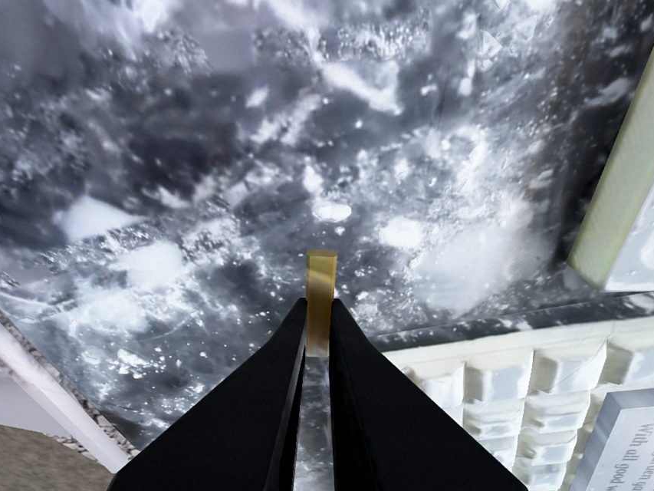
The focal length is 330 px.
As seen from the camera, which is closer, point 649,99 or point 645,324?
point 649,99

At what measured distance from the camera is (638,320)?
5.86 inches

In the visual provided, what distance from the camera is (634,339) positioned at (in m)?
0.144

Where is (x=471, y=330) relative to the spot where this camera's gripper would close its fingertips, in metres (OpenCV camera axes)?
(0.074, 0.018, 0.048)

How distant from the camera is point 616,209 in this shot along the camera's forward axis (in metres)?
0.124

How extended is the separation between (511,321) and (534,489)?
0.410 feet

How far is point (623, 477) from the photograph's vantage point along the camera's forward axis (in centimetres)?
19.3

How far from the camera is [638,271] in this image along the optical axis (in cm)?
12.8

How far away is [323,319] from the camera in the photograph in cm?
11.1

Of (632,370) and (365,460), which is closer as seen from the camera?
(365,460)

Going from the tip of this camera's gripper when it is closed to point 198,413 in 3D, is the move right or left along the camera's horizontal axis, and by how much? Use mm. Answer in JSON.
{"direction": "left", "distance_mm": 18}

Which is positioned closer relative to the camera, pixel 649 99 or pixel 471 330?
pixel 649 99

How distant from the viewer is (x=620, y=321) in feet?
0.492

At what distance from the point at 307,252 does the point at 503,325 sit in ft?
0.382

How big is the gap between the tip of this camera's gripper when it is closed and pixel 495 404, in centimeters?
11.5

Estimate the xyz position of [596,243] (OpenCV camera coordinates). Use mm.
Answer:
(106, -1, 133)

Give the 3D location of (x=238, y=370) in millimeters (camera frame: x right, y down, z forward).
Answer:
(-18, 25, 64)

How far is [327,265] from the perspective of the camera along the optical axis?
100 millimetres

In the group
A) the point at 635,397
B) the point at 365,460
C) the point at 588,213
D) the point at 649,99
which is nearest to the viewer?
the point at 365,460

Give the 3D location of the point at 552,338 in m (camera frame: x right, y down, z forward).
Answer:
(0.100, 0.041, 0.150)

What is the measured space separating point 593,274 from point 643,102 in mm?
63

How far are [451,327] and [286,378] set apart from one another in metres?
0.128

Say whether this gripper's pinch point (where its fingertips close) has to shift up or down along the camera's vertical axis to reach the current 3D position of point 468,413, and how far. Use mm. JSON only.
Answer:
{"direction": "down", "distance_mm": 65}

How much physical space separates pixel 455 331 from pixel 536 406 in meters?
0.055

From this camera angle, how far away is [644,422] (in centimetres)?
16.5

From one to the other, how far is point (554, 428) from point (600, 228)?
108 millimetres

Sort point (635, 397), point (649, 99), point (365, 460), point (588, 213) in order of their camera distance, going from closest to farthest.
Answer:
point (365, 460), point (649, 99), point (588, 213), point (635, 397)
